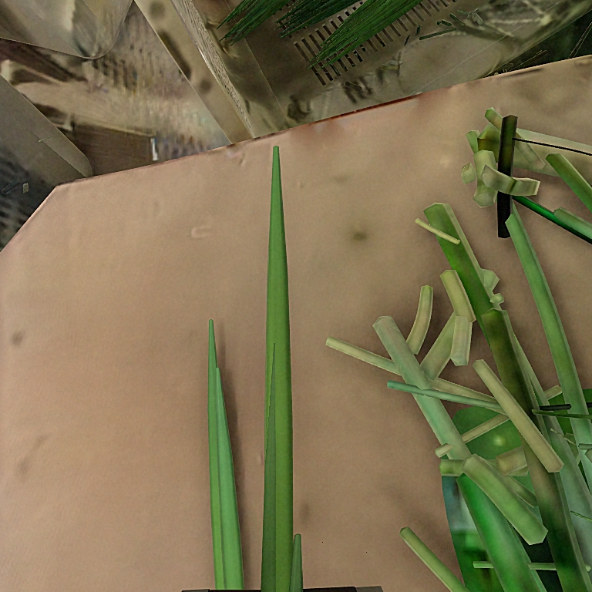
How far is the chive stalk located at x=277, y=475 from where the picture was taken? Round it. 0.08 meters
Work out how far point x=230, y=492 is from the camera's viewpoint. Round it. 0.13 meters
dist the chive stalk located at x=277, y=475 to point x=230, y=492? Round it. 0.07 meters
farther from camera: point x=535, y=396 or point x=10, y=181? point x=10, y=181
